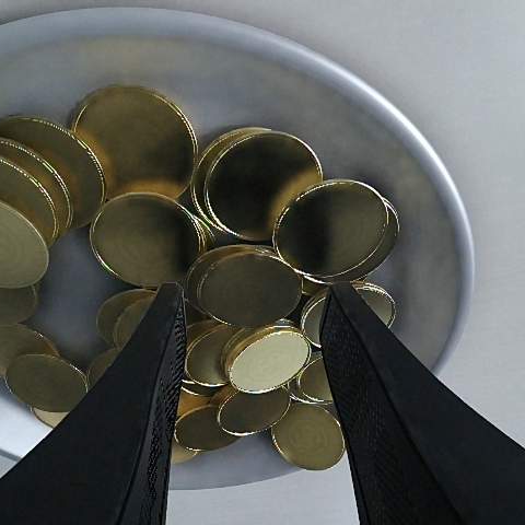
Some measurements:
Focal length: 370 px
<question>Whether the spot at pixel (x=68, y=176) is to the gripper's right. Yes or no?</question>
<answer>No</answer>
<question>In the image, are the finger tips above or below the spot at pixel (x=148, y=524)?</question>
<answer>Above</answer>
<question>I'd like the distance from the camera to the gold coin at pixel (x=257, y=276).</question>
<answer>Around 4.5 in</answer>
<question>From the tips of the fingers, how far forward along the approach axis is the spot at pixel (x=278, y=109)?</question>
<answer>Around 0.8 in</answer>
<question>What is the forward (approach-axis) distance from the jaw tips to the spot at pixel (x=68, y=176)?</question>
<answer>Around 0.6 in</answer>
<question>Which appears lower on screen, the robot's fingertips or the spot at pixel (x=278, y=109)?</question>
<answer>The robot's fingertips</answer>
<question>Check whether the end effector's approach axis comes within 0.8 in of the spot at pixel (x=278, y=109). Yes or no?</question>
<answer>No</answer>
